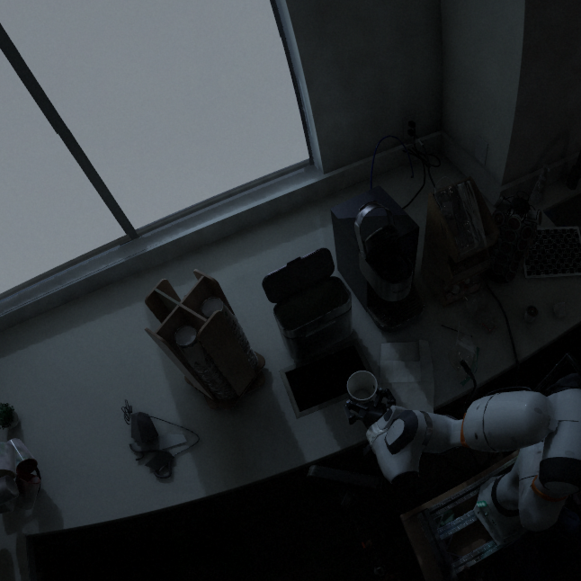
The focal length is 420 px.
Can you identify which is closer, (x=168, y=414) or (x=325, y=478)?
(x=325, y=478)

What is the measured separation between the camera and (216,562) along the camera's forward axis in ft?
5.925

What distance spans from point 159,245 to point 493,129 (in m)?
1.464

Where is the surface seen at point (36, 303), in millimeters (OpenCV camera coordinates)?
(-1157, 65, 1684)

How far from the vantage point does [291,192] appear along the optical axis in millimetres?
1766

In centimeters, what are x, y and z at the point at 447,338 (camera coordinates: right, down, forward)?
(54.9, 16.3, 139.9)

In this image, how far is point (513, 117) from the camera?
1.318 metres

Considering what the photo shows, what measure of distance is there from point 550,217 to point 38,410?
2.412 metres

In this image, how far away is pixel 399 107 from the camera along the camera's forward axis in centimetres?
165.3

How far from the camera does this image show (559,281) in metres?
1.431

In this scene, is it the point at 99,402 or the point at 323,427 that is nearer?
the point at 323,427

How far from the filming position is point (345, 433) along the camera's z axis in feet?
4.197

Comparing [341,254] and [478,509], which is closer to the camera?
[478,509]

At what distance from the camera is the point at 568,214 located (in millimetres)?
1783

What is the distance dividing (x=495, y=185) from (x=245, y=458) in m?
1.420

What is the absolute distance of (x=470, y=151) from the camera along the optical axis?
169.6 centimetres

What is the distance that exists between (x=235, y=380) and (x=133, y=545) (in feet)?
4.592

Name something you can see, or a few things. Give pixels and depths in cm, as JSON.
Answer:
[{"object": "coffee maker", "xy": [373, 218], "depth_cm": 131.4}, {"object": "wooden cup dispenser", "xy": [184, 311], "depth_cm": 108.5}, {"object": "bin", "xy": [316, 321], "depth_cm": 127.8}]
